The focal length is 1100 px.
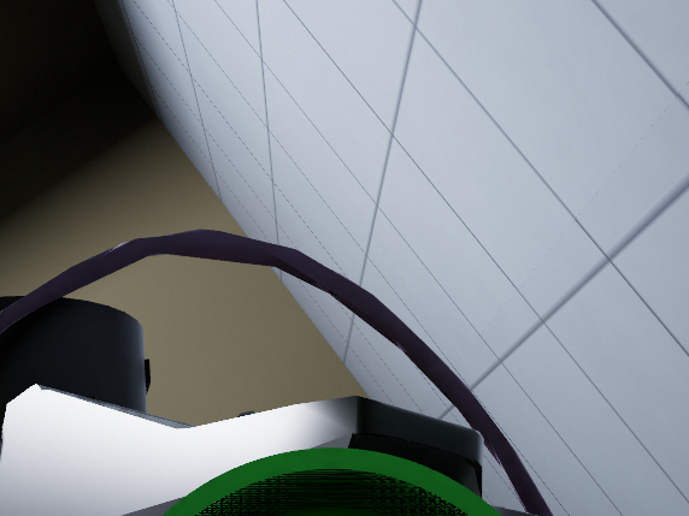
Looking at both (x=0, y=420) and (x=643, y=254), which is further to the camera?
(x=643, y=254)

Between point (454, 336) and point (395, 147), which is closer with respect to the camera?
point (395, 147)

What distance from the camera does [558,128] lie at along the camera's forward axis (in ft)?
3.44

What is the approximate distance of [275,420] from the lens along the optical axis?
0.09m

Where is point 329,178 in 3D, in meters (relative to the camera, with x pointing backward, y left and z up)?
(-2.003, 0.027, 0.144)

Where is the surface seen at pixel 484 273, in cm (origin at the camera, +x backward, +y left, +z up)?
(-154.3, -19.5, -2.2)

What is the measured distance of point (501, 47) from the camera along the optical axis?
3.431 feet

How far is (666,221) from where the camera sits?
979 millimetres

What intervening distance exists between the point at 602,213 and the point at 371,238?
0.95 meters

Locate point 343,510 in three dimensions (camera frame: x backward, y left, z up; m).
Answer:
(-0.086, 0.000, -0.020)

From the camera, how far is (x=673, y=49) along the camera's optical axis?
2.635 feet

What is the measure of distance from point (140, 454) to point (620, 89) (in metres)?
0.85

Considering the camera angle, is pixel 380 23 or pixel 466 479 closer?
pixel 466 479

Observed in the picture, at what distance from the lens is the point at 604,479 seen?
1673 mm

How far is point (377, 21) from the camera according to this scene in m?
1.29

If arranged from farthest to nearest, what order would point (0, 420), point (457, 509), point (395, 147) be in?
point (395, 147), point (0, 420), point (457, 509)

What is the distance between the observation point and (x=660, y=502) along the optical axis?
4.925ft

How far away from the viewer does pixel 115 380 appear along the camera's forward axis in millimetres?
245

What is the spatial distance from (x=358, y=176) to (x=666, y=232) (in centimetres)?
86.9

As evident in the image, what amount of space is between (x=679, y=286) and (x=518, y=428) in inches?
37.37

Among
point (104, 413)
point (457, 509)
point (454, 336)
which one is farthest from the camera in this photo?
point (454, 336)

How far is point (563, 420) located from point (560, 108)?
76.1cm

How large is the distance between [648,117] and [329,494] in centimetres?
85.6
